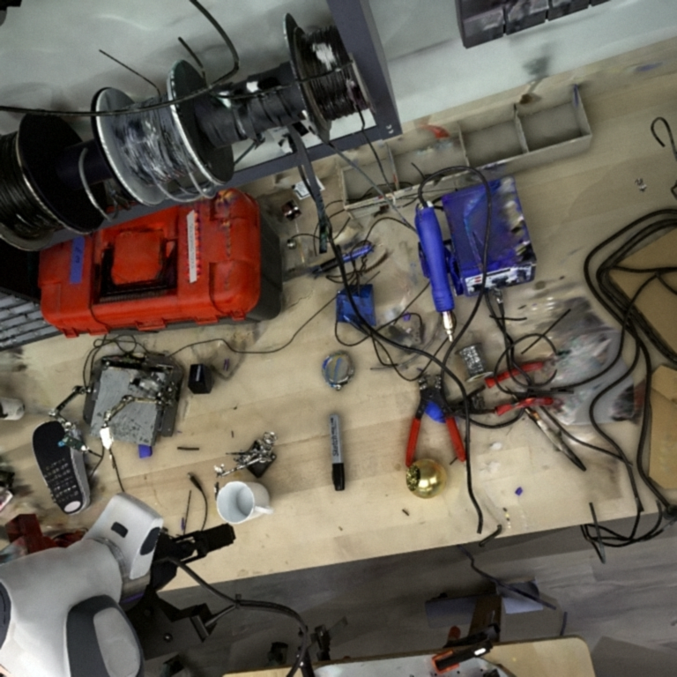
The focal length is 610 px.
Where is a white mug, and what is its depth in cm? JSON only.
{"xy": [240, 496], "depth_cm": 116.8}
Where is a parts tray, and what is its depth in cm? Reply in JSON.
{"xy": [505, 139], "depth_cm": 117.2}
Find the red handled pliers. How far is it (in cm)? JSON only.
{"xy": [429, 396], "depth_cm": 110.8}
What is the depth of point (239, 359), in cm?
123.7
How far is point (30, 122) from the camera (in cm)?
83.1
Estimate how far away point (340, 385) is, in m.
1.160
